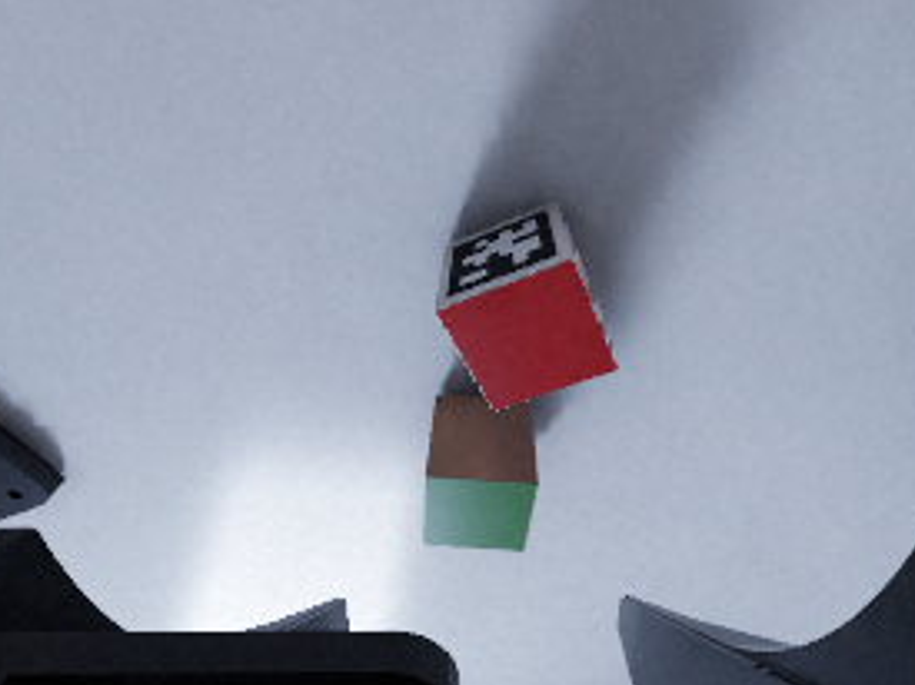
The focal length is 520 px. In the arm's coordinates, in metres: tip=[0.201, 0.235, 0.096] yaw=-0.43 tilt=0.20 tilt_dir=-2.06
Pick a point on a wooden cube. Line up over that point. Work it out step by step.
Wooden cube: at (467, 510)
Spot straight below the gripper: (484, 491)
Offset right in the image ≈ -0.005 m
Offset up in the image ≈ -0.010 m
Image right, in the arm's axes = (cos(yaw), sin(yaw)) = (cos(-0.43), sin(-0.43)) = (0.909, -0.417)
Image up, in the arm's axes = (-sin(yaw), cos(yaw)) = (0.417, 0.909)
Move = offset right × image right + offset up × image up = -0.005 × (0.909, -0.417) + (-0.010) × (0.417, 0.909) = (-0.009, -0.007) m
Goal = tip + move = (0.201, 0.235) + (-0.009, -0.007) = (0.192, 0.228) m
Distance to move = √((-0.009)² + (-0.007)²) = 0.011 m
Lined up before the move (within 0.02 m)? 0.011 < 0.02, so yes
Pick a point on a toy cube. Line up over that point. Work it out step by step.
Toy cube: at (544, 347)
Spot straight below the gripper: (484, 491)
Offset right in the image ≈ 0.017 m
Offset up in the image ≈ 0.061 m
Image right, in the arm's axes = (cos(yaw), sin(yaw)) = (cos(-0.43), sin(-0.43)) = (0.909, -0.417)
Image up, in the arm's axes = (-sin(yaw), cos(yaw)) = (0.417, 0.909)
Move = offset right × image right + offset up × image up = 0.017 × (0.909, -0.417) + 0.061 × (0.417, 0.909) = (0.041, 0.048) m
Goal = tip + move = (0.201, 0.235) + (0.041, 0.048) = (0.242, 0.283) m
Distance to move = √(0.041² + 0.048²) = 0.063 m
Lined up before the move (within 0.02 m)? 0.063 ≥ 0.02, so no
